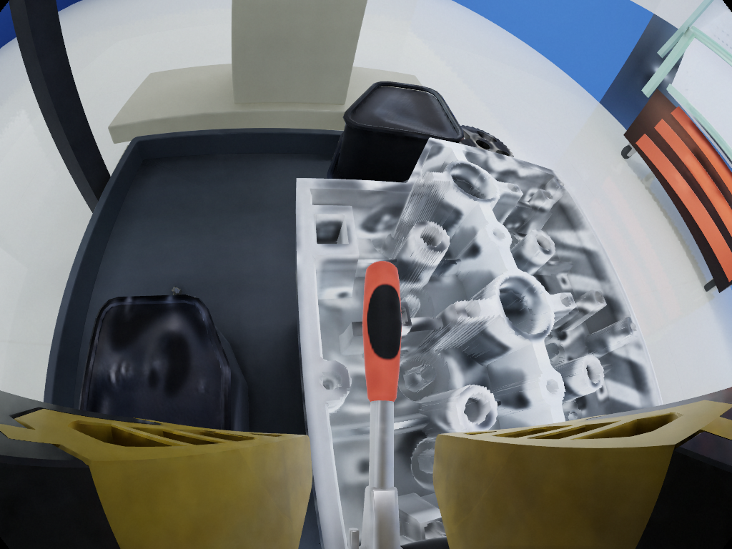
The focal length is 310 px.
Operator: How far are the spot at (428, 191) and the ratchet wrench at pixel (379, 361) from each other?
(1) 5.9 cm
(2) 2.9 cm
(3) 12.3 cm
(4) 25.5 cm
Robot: 3
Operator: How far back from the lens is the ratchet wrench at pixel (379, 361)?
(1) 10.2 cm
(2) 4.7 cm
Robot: 1
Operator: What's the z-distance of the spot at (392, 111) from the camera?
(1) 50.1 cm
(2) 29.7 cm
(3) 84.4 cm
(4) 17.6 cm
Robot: 2
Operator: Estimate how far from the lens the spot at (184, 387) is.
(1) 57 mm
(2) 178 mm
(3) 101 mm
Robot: 2
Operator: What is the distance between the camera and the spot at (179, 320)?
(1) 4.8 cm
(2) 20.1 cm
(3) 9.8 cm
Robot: 2
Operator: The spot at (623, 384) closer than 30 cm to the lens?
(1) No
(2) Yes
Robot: 2
